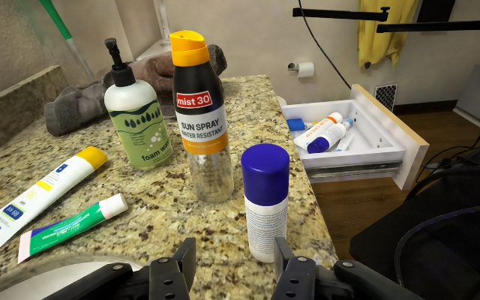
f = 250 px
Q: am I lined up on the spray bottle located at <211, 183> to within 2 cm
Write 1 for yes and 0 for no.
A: 0
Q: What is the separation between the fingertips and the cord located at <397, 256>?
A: Looks like 28.6 cm.
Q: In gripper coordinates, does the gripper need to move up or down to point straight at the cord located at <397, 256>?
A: To aim directly at the cord located at <397, 256>, the end effector must shift, in its own frame, down.
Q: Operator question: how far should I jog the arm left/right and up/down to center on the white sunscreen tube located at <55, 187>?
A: Just 24.5 cm to the left and 2.3 cm up.
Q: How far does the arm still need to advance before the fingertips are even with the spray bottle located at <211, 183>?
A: Estimated 12.9 cm.
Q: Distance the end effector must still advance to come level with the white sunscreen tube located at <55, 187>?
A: Around 17.1 cm forward.
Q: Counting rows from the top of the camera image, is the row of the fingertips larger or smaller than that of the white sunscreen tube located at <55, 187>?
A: The row number is larger for the fingertips.
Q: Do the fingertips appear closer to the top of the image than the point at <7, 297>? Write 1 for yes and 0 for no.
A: 1.
